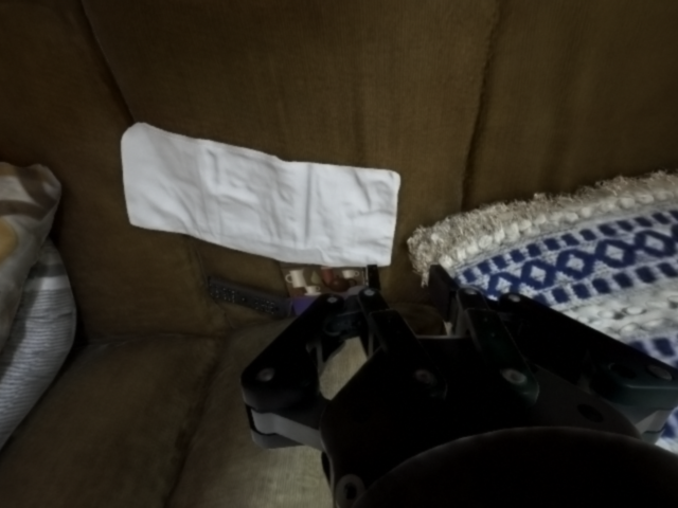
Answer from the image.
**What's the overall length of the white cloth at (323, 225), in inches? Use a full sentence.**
The real-world length of the white cloth at (323, 225) comes to approximately 17.9in.

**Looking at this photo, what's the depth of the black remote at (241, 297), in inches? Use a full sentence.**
Along the camera's viewing axis, the black remote at (241, 297) is 19.5in out.

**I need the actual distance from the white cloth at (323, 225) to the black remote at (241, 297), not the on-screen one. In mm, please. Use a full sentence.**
The distance of the white cloth at (323, 225) from the black remote at (241, 297) is about 240mm.

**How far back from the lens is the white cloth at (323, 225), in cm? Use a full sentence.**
From the lens, the white cloth at (323, 225) is about 41.3cm away.

